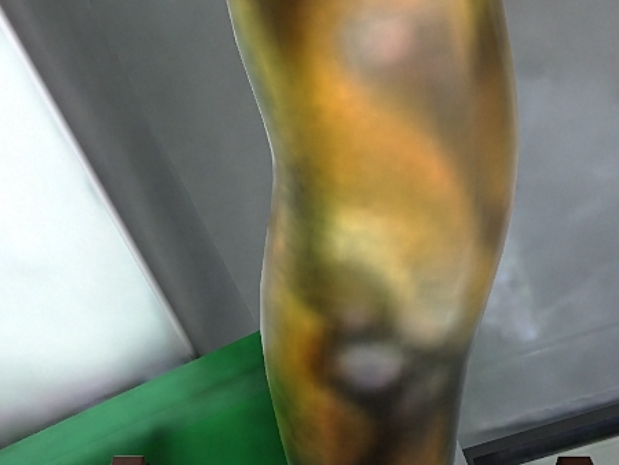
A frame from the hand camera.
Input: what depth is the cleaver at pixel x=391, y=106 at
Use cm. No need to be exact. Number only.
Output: 9
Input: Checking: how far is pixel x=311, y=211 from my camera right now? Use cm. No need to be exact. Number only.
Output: 9
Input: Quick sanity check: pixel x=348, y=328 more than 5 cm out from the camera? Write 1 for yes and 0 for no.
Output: 1
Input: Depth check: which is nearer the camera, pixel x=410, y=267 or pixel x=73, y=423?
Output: pixel x=410, y=267
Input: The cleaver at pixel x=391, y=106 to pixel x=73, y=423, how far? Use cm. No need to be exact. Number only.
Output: 9
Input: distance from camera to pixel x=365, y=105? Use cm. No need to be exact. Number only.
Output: 9
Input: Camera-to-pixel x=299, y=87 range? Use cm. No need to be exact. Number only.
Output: 9
